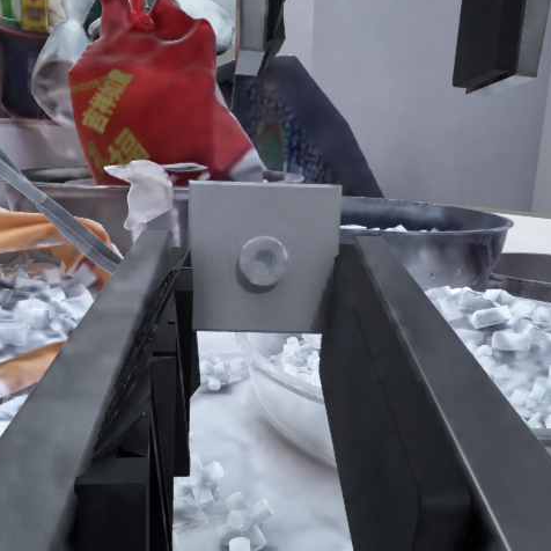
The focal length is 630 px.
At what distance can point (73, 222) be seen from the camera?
31.2 centimetres

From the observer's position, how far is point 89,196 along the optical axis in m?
0.62

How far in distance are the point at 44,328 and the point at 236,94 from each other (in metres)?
0.77

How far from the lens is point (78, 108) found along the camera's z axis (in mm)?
665

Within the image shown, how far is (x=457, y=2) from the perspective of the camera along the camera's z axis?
1.63m

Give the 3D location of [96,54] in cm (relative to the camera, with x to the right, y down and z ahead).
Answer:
(-19.2, -23.6, 68.8)

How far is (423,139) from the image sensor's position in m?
1.64

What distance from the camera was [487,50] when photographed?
4.21 inches

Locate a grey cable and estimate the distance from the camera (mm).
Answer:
(96, 248), 326 mm

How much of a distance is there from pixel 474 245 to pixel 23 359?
343 millimetres

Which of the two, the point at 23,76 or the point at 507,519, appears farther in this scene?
the point at 23,76

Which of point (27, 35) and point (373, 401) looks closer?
point (373, 401)

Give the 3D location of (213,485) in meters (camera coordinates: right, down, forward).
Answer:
(-0.026, 0.087, 0.255)

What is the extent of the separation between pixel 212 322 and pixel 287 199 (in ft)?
0.06

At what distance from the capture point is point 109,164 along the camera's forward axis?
26.30 inches

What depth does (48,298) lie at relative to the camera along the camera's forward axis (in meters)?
0.39

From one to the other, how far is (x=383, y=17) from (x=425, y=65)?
0.20 meters

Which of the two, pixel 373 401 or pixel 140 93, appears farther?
pixel 140 93
